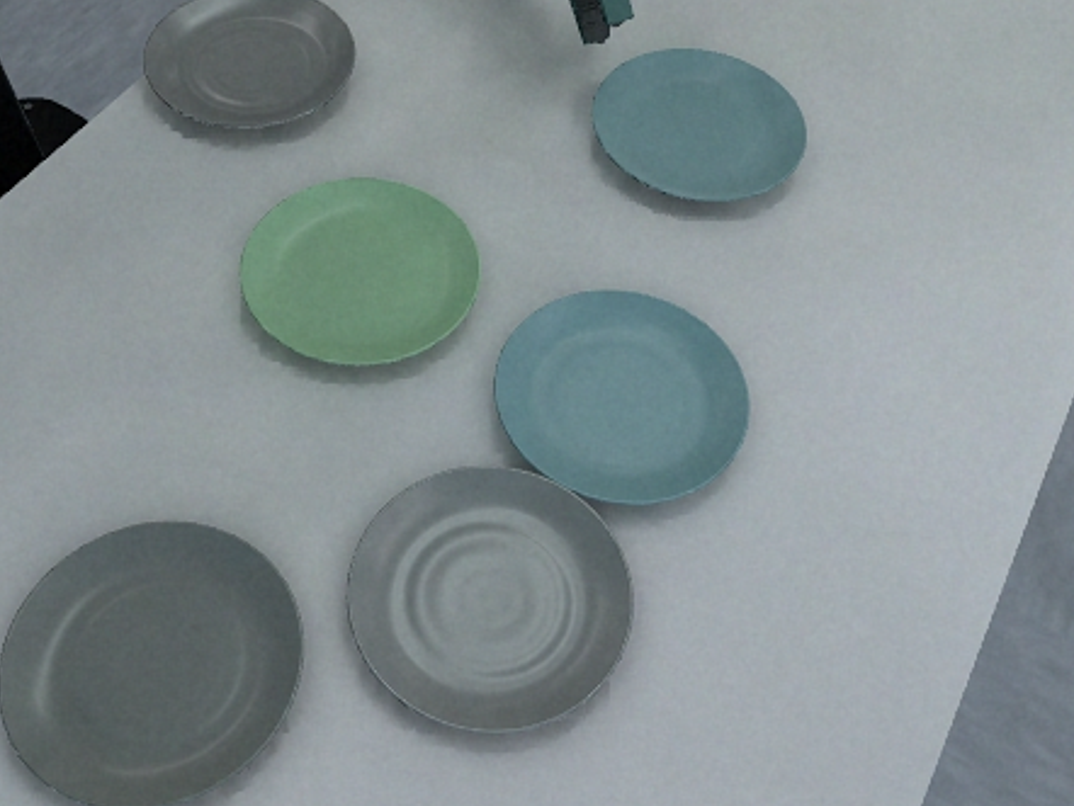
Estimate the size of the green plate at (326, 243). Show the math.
Real size: about 18.2 cm
Opposite edges: (240, 271), (481, 271)
Size in pixels = 481 - 240 = 241 px
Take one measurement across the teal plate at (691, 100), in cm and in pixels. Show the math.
Real size: about 18.3 cm
Opposite edges: (593, 125), (806, 125)
Size in pixels = 806 - 593 = 213 px
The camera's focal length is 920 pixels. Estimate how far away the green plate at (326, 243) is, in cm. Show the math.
Depth = focal length * real size / size in pixels = 920 * 18.2 / 241 = 69.5 cm
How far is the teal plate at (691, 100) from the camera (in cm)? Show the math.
Depth = focal length * real size / size in pixels = 920 * 18.3 / 213 = 79.0 cm
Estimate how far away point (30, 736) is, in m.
0.54
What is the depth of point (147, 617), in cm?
58.4
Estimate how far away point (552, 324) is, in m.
0.69
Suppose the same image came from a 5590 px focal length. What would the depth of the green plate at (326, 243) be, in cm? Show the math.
Depth = focal length * real size / size in pixels = 5590 * 18.2 / 241 = 422.1 cm
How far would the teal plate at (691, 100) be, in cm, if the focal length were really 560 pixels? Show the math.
Depth = focal length * real size / size in pixels = 560 * 18.3 / 213 = 48.1 cm
